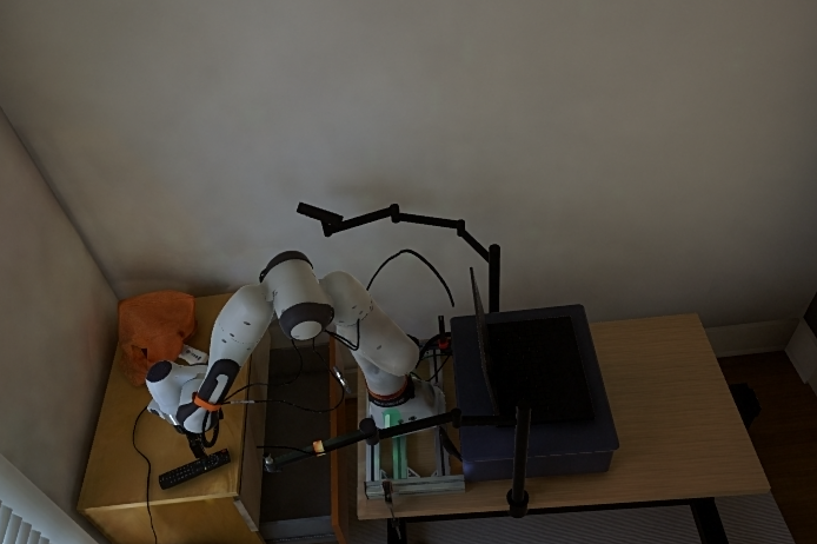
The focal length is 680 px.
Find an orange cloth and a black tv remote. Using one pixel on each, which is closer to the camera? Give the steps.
Orange cloth: pixel (143, 320), depth ≈ 219.6 cm
Black tv remote: pixel (194, 468), depth ≈ 196.4 cm
Depths: 196.4 < 219.6
Closer to the camera: black tv remote
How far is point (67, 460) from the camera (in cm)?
200.0
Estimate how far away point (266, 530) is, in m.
2.205
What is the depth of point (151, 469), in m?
2.012
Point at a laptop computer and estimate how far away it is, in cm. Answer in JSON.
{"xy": [533, 351], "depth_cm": 189.0}
